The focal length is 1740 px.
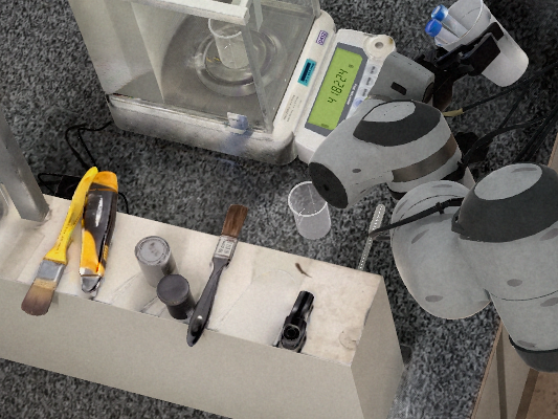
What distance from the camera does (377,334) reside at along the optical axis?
201.2 centimetres

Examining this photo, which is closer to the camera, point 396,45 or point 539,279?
point 539,279

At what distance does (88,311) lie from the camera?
2.04 metres

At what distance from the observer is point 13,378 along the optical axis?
224.1 centimetres

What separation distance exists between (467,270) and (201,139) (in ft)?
2.30

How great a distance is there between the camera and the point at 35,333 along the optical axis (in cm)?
215.2

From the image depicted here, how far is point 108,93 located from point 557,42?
0.62 metres

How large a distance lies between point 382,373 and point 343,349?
0.15 meters

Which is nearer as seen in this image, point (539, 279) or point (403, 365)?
point (539, 279)

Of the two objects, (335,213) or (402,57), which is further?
(335,213)

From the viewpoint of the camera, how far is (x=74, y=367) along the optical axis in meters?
2.20

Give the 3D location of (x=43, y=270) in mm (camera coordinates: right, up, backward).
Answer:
(-275, -72, -2030)

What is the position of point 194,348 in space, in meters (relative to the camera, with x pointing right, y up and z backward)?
(-0.099, -0.162, -2.028)

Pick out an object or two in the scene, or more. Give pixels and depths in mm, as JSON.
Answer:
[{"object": "utility knife", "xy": [105, 195], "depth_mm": 2056}, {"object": "yellow handled paintbrush", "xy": [44, 283], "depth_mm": 2021}, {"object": "grey canister", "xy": [149, 273], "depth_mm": 1978}, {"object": "dark handled paintbrush", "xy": [223, 245], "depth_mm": 2017}, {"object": "small clear beaker", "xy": [309, 217], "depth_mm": 2234}]

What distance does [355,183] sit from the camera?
2060 mm

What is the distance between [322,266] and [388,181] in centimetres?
14.0

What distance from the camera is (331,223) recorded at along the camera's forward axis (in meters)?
2.29

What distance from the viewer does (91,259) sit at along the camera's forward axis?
2.02 m
